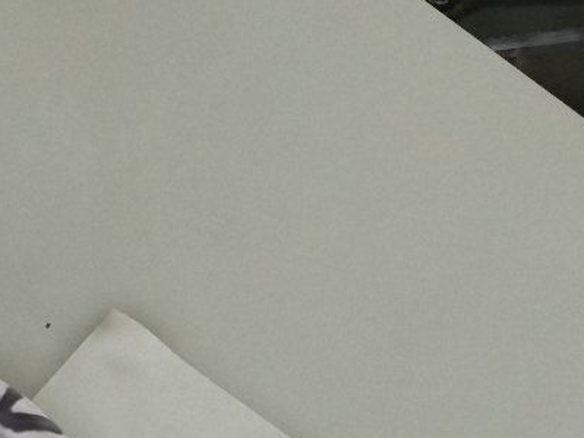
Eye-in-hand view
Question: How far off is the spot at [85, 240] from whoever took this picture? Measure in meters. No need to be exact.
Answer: 0.33 m

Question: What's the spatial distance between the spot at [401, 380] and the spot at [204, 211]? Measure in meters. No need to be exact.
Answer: 0.09 m

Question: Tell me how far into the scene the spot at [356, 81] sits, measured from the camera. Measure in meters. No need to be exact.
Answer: 0.39 m

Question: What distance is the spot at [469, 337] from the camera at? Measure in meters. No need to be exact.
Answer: 0.37 m

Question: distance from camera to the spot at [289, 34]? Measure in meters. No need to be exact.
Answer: 0.39 m

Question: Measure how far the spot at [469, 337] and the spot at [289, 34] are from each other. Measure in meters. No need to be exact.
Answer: 0.13 m

